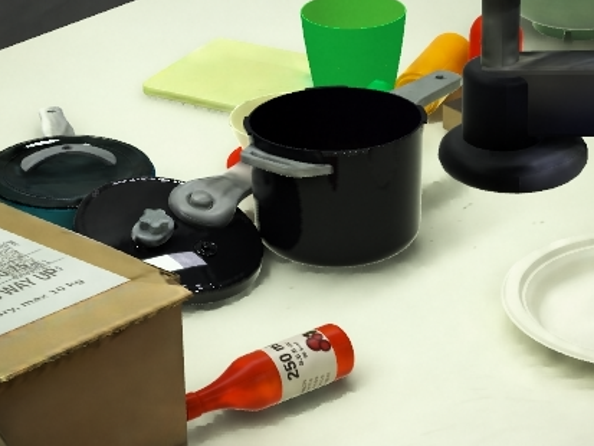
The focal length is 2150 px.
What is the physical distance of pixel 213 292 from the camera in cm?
132.3

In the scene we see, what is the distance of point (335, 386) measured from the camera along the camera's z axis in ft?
4.063

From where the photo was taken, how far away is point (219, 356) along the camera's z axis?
127.4cm

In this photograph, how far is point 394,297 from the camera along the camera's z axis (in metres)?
1.334

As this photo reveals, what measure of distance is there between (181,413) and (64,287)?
0.107m

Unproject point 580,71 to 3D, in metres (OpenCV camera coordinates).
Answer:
(0.094, -0.050, 0.711)

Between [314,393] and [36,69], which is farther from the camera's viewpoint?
[36,69]

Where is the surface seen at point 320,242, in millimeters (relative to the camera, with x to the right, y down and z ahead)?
(15, 12, 1354)

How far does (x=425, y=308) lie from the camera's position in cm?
132.0

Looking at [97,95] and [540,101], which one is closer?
[540,101]

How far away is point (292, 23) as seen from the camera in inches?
69.53

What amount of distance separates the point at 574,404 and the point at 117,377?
0.270 metres

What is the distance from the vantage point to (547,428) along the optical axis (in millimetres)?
1191

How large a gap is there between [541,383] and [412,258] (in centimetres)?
17.5

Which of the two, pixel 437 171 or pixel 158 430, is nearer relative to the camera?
pixel 158 430

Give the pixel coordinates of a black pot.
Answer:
[314, 157]

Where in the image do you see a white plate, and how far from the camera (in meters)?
[567,292], 1.328 meters

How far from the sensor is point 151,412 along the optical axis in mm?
1144

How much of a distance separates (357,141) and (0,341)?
17.37 inches
